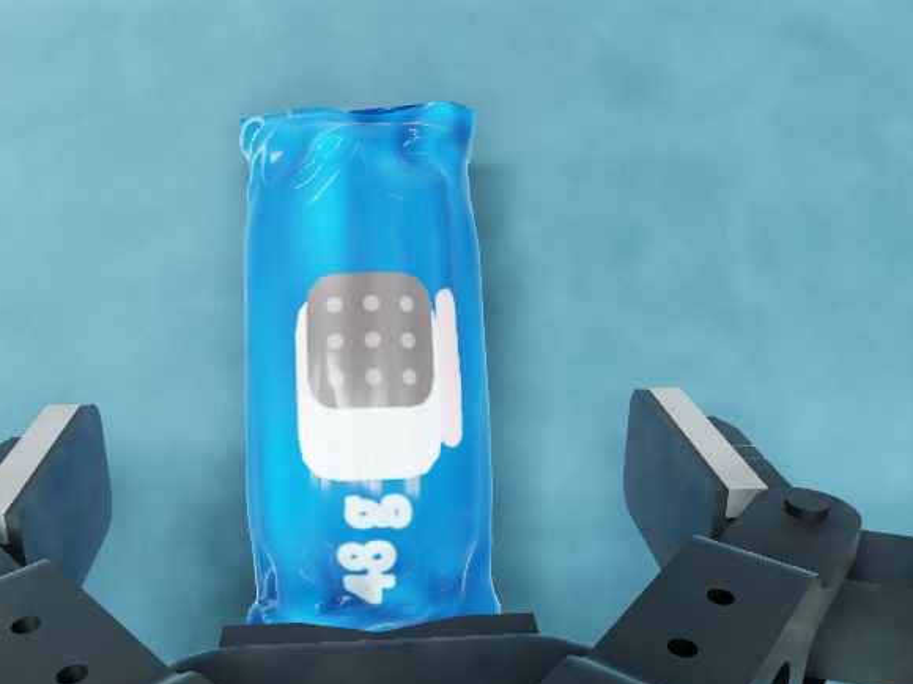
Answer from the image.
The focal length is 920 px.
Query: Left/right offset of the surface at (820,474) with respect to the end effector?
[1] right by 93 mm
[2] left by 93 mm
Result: 1
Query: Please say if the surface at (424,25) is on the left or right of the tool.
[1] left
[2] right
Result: 2
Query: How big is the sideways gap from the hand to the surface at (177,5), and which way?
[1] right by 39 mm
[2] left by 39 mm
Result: 2
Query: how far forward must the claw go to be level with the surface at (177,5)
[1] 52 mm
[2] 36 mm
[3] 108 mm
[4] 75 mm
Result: 4
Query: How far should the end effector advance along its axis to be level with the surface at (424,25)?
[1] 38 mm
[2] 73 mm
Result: 2
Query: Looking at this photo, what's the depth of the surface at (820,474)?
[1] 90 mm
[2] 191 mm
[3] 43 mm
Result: 2
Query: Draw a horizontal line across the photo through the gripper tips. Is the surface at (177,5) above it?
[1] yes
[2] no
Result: 1
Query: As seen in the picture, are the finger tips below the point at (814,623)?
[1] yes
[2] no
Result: 2
